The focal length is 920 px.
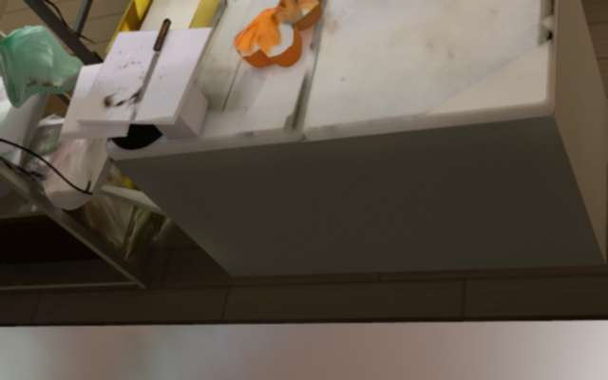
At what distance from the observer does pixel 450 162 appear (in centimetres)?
219.7

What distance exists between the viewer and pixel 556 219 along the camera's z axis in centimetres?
235.0

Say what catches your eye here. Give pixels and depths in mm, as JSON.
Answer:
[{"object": "pale green bag", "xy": [31, 75], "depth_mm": 2692}, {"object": "orange cloth", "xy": [256, 48], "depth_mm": 2321}, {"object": "white board", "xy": [127, 54], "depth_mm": 2378}, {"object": "large box", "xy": [505, 212], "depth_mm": 2359}]

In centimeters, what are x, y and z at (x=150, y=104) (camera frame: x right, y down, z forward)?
(-37.4, -20.9, 224.1)

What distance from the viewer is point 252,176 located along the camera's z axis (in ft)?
7.92

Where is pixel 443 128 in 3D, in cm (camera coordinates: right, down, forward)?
(31.4, -13.8, 207.7)

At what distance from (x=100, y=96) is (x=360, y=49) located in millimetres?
670

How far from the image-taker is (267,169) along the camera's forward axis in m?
2.37

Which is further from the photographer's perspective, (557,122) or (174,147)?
(174,147)

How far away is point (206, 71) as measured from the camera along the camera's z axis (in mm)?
2431

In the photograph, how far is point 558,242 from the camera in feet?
8.05

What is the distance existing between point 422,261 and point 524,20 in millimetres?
868

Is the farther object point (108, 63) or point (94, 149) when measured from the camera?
point (94, 149)

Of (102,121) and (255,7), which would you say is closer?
(102,121)

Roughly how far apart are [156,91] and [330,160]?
0.46 metres

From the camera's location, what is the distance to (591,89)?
2.48 meters

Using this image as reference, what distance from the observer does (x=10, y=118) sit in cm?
279.4

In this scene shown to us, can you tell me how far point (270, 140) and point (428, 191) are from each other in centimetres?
42.7
